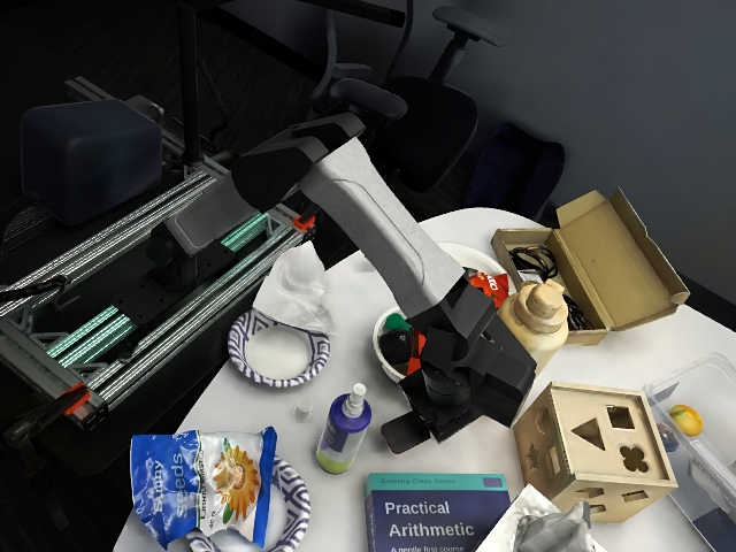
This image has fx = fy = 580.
depth of the wooden shape sorter cube at (542, 451)
Report lengths in cm.
80.6 centimeters.
How far is the surface at (512, 245) to the surface at (466, 85), in cm?
146.2 centimeters.
Tell me the distance between the camera and the blue snack bag at (212, 475). Report lengths in cm.
68.7 centimeters.
What's the depth of the surface at (466, 85) in this frame, in cm?
244.5 centimeters.
Determine the additional camera distance of the cardboard box at (630, 263) over the spray bottle at (339, 430). Report lengths in cm.
36.8 centimeters.
Which object, the surface at (67, 328) or the surface at (726, 64), has more distance to the camera?
The surface at (726, 64).
what is the distance from camera to the surface at (298, 277) minus the distance to the surface at (484, 373)
Report lengths in cm.
39.9 centimeters.
